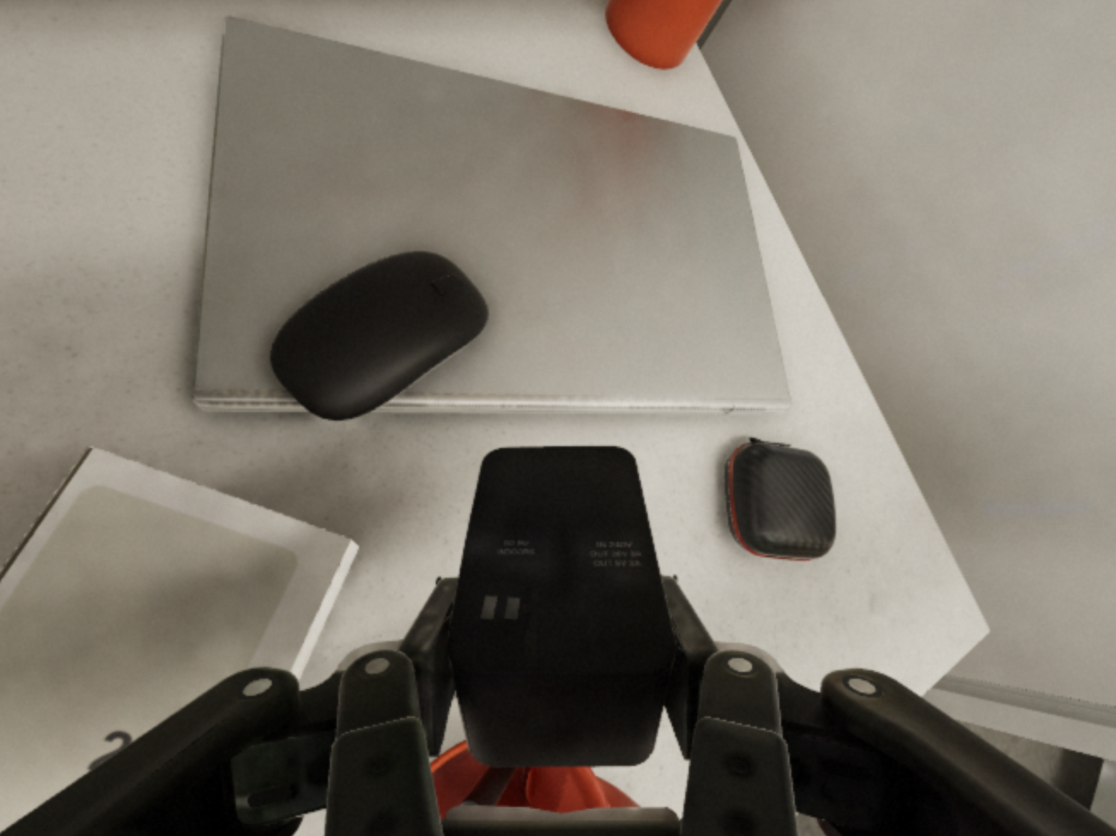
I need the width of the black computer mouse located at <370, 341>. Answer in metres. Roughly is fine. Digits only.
0.06
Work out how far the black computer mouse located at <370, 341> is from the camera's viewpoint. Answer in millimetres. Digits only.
233
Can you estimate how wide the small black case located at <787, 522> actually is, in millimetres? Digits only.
70
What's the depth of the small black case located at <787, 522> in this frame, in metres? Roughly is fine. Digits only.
0.31
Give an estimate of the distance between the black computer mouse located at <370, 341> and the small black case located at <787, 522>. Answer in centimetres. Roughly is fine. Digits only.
26
